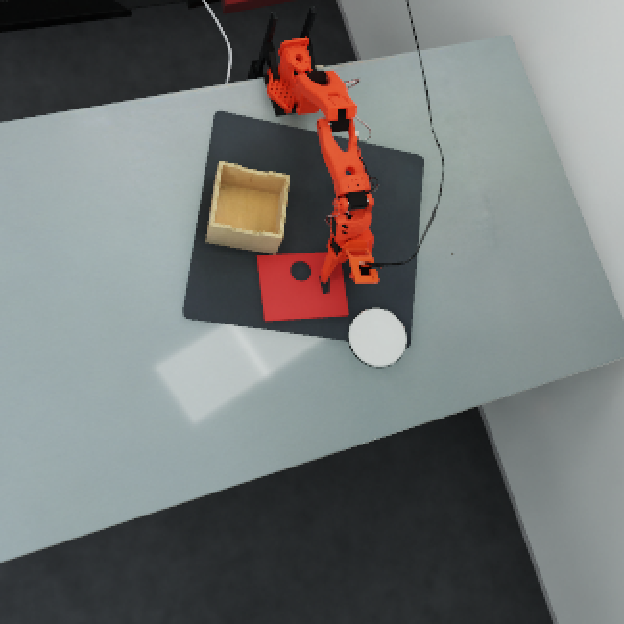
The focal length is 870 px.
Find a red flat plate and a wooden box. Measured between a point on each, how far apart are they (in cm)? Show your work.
Red flat plate: pixel (288, 294), depth ≈ 152.0 cm
Wooden box: pixel (240, 198), depth ≈ 153.7 cm
Gap across the image ≈ 19.1 cm
Depth gap = 153.7 − 152.0 = 1.7 cm
Distance = √(gap across the image² + depth gap²) = √(19.1² + 1.7²) = 19.2 cm
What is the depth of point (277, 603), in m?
2.12
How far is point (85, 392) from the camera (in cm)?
139.6
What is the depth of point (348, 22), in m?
2.57
